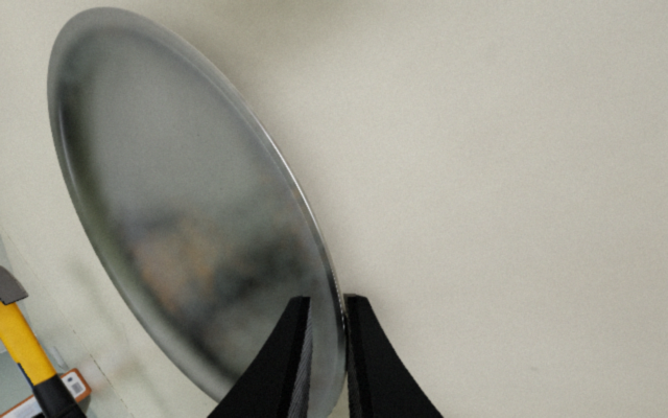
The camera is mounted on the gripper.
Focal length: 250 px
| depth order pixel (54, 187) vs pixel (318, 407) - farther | Pixel (54, 187) |
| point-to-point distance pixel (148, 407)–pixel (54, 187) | 35 cm |
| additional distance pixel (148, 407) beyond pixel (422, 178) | 32 cm |
